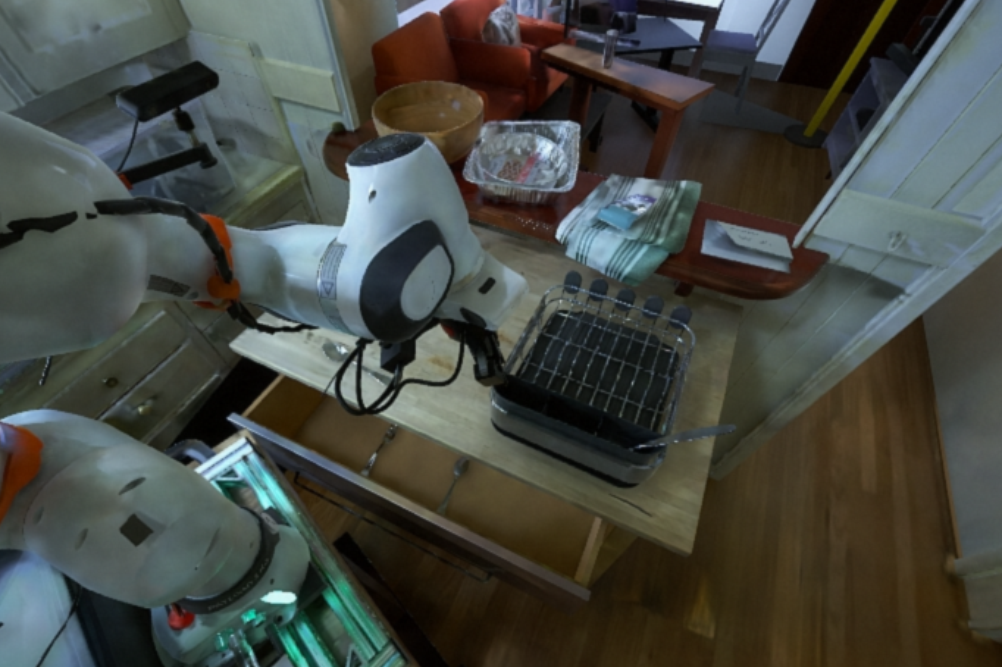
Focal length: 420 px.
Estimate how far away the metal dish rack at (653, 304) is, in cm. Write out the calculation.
Actual span ~ 33.7 cm
Opposite edges: (533, 313), (685, 374)
Span in the image = sqrt((685 - 533)**2 + (374 - 313)**2) = 164 px
Depth = focal length * actual span / span in the image = 420 * 33.7 / 164 = 86.3 cm
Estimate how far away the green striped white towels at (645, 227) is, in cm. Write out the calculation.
Actual span ~ 26.4 cm
Opposite edges: (578, 205), (685, 241)
Span in the image = sqrt((685 - 578)**2 + (241 - 205)**2) = 113 px
Depth = focal length * actual span / span in the image = 420 * 26.4 / 113 = 98.1 cm
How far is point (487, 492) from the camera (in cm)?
101.6
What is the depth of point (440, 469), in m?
1.050
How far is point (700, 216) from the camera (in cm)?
101.3
